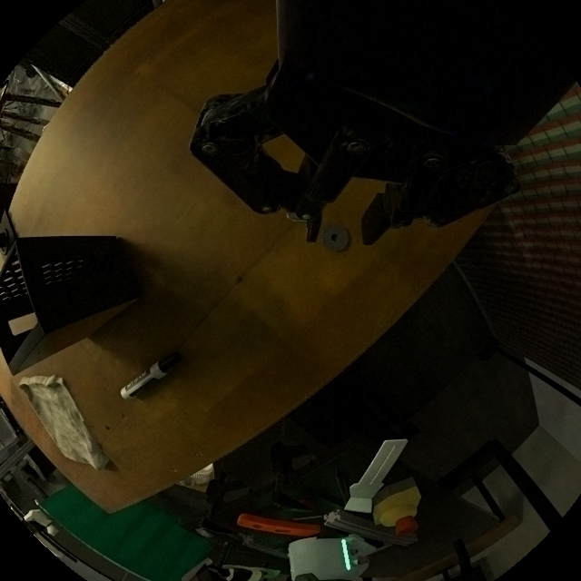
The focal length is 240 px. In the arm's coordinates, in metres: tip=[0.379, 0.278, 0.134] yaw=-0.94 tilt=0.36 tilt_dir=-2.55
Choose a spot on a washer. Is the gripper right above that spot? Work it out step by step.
Washer: at (327, 236)
Going straight down, the gripper lands at: (329, 236)
Error right in the picture ≈ -0.002 m
Error up in the picture ≈ -0.001 m
Picture right, in the arm's axes = (cos(yaw), sin(yaw)) = (cos(-0.94), sin(-0.94)) = (0.590, -0.808)
Picture up, in the arm's axes = (-sin(yaw), cos(yaw)) = (0.808, 0.590)
Move = error right · picture right + error up · picture up = -0.002 · (0.590, -0.808) + (-0.001) · (0.808, 0.590) = (-0.002, 0.001) m
Target = tip + move = (0.379, 0.278) + (-0.002, 0.001) = (0.377, 0.279) m
Length of the move = √((-0.002)² + 0.001²) = 0.002 m
Lined up (within 0.02 m)? 0.002 < 0.02, so yes
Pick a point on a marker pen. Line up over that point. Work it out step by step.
Marker pen: at (136, 388)
Going straight down, the gripper lands at: (329, 236)
Error right in the picture ≈ -0.221 m
Error up in the picture ≈ -0.175 m
Picture right, in the arm's axes = (cos(yaw), sin(yaw)) = (cos(-0.94), sin(-0.94)) = (0.590, -0.808)
Picture up, in the arm's axes = (-sin(yaw), cos(yaw)) = (0.808, 0.590)
Move = error right · picture right + error up · picture up = -0.221 · (0.590, -0.808) + (-0.175) · (0.808, 0.590) = (-0.272, 0.075) m
Target = tip + move = (0.379, 0.278) + (-0.272, 0.075) = (0.107, 0.353) m
Length of the move = √((-0.272)² + 0.075²) = 0.282 m
Lined up before the move (within 0.02 m)? 0.282 ≥ 0.02, so no
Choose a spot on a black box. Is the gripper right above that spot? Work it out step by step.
Black box: at (104, 297)
Going straight down, the gripper lands at: (329, 236)
Error right in the picture ≈ -0.204 m
Error up in the picture ≈ -0.052 m
Picture right, in the arm's axes = (cos(yaw), sin(yaw)) = (cos(-0.94), sin(-0.94)) = (0.590, -0.808)
Picture up, in the arm's axes = (-sin(yaw), cos(yaw)) = (0.808, 0.590)
Move = error right · picture right + error up · picture up = -0.204 · (0.590, -0.808) + (-0.052) · (0.808, 0.590) = (-0.162, 0.134) m
Target = tip + move = (0.379, 0.278) + (-0.162, 0.134) = (0.217, 0.412) m
Length of the move = √((-0.162)² + 0.134²) = 0.210 m
Lined up (within 0.02 m)? 0.210 ≥ 0.02, so no
